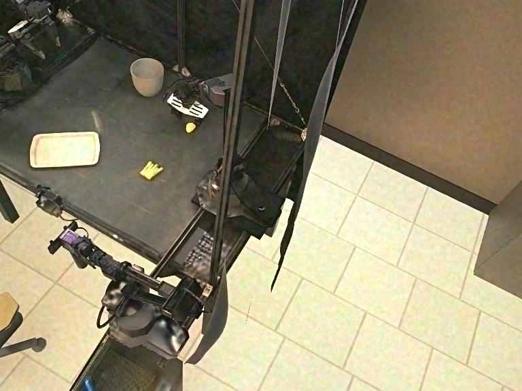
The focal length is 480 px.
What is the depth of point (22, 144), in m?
1.700
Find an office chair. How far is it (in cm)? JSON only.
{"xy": [8, 326], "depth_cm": 145.1}
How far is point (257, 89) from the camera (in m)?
1.893
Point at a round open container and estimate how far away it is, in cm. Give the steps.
Pixel: (147, 78)
Edge pixels: (147, 58), (147, 96)
Size in the image = 96 − 58 = 38 px
Physical size ≈ 14.6 cm
Distance from the camera = focal length × physical size ÷ size in the image = 480 × 14.6 ÷ 38 = 184.4 cm
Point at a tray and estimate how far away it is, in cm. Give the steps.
Pixel: (75, 149)
Edge pixels: (29, 151), (99, 148)
Size in the image = √((99 − 29)² + (151 − 148)²) = 70 px
Physical size ≈ 23.2 cm
Distance from the camera = focal length × physical size ÷ size in the image = 480 × 23.2 ÷ 70 = 159.1 cm
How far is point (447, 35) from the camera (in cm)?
214.8
